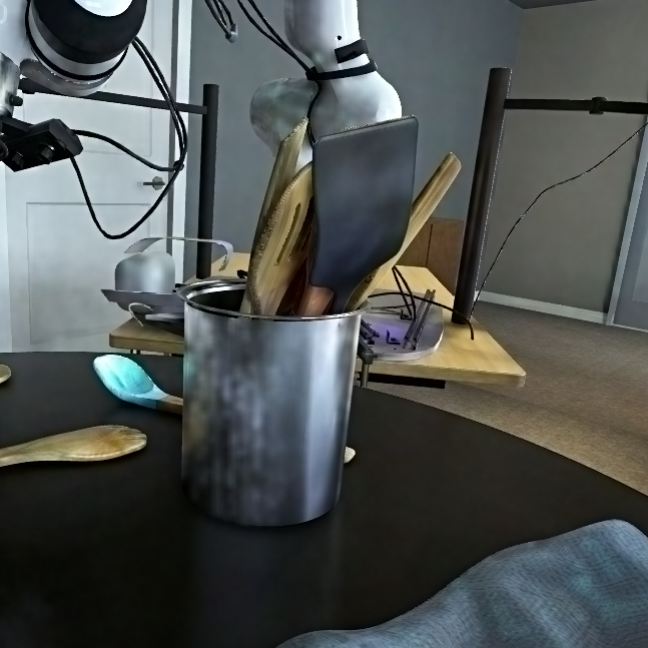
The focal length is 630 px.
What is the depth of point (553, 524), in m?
0.483
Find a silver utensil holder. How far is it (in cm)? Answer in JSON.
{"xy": [265, 471], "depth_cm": 43.6}
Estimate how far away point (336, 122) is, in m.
0.965
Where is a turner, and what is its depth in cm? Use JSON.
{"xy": [357, 194], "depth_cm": 35.6}
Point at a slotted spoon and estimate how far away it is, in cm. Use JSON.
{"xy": [271, 257], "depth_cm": 36.1}
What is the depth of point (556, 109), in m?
1.118
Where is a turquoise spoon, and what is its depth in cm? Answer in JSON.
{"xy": [140, 393], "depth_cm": 69.1}
